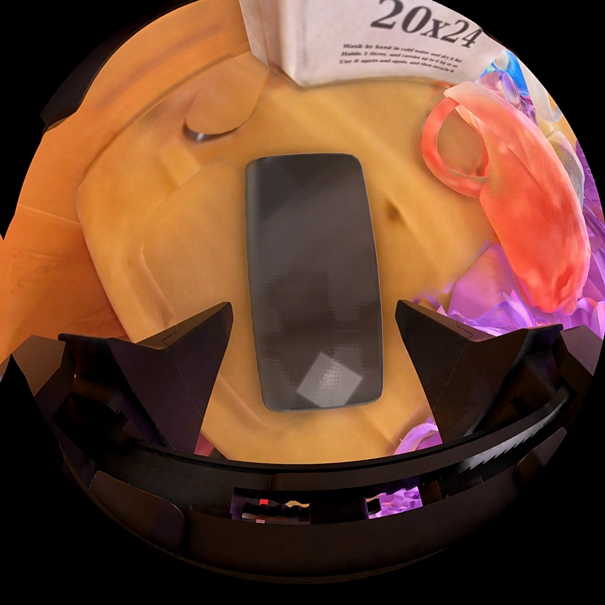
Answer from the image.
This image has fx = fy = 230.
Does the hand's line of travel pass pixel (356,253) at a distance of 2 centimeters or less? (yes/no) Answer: No
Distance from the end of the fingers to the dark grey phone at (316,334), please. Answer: Approximately 1.9 centimeters
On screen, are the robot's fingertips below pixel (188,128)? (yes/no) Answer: Yes
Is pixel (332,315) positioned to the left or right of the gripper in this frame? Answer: Right
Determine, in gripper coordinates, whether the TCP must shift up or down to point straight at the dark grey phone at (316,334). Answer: Down
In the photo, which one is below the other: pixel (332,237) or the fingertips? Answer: The fingertips
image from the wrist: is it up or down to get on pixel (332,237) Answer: Up
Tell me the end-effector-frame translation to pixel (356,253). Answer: 2.4 centimeters right / 2.3 centimeters up / 2.5 centimeters forward
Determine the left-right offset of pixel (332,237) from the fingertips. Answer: 1.1 centimeters right
